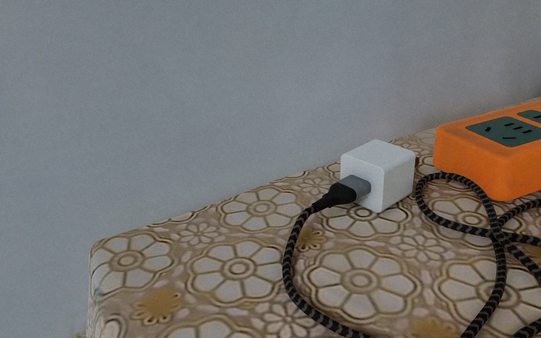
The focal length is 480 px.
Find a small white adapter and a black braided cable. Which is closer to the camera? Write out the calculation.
Small white adapter: at (367, 168), depth ≈ 24.9 cm
Black braided cable: at (498, 243), depth ≈ 21.9 cm
Comparison: 21.9 < 24.9
Closer to the camera: black braided cable
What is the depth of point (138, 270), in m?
0.227
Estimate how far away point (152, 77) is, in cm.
25.8
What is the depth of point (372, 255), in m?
0.225
